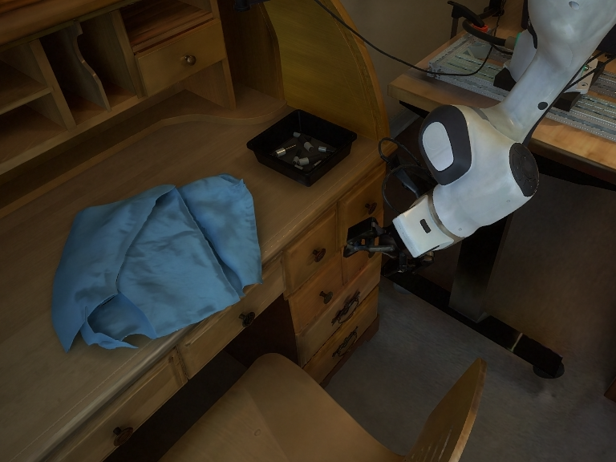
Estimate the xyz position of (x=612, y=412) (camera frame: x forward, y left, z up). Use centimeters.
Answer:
(140.5, -89.2, -53.3)

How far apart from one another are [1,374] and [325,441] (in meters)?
0.586

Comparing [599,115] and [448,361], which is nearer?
[599,115]

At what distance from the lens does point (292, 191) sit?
102.2 cm

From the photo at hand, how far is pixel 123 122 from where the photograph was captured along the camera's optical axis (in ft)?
3.921

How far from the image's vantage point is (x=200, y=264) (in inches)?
33.90

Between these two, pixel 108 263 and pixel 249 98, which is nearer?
pixel 108 263

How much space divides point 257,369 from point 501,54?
3.133 ft

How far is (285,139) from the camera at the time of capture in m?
1.136

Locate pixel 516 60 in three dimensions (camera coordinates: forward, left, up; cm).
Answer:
(103.1, -44.1, 36.1)

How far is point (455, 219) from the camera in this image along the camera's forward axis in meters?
0.681

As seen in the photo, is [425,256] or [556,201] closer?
[425,256]

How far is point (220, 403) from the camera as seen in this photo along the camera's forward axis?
1.085 metres

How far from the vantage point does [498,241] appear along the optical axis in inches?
49.34

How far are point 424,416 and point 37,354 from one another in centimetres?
105.3

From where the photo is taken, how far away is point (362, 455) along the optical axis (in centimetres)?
100.3

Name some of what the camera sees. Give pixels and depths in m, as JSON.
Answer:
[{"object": "black tray", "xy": [308, 123], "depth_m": 1.138}, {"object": "blue cloth", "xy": [154, 235], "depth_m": 0.900}]

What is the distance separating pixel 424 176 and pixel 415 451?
44.1 centimetres
